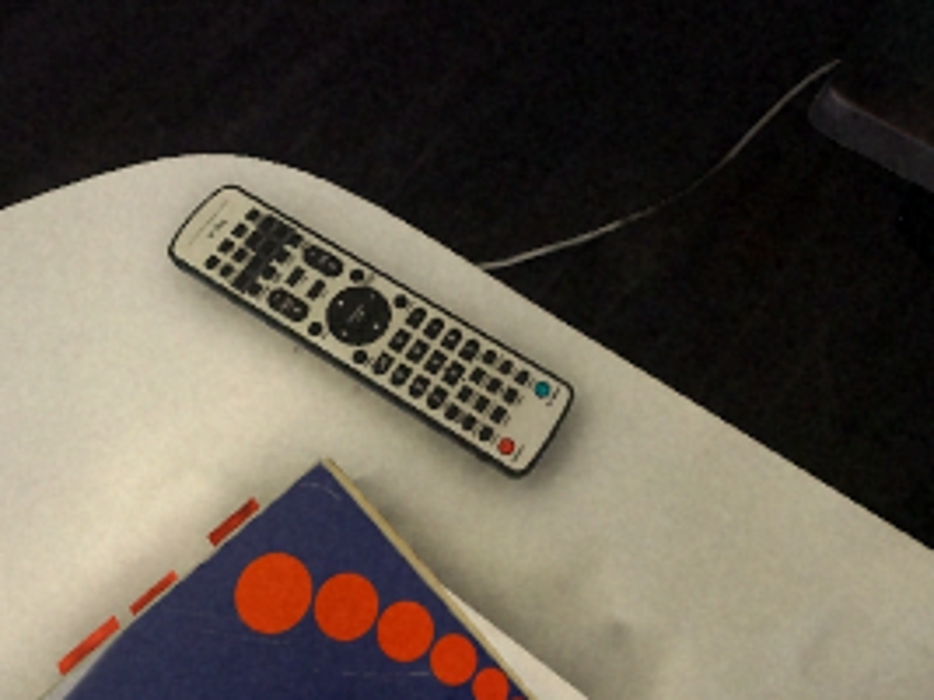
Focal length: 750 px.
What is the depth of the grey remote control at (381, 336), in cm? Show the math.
Real size ≈ 20.5 cm
Opposite edges: (185, 219), (552, 439)
Size in the image = √((552 − 185)² + (439 − 219)²) = 428 px
Distance from the camera = focal length × real size ÷ size in the image = 750 × 20.5 ÷ 428 = 35.9 cm
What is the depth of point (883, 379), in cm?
115.4
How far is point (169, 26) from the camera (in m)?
1.406
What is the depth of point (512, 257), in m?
1.220
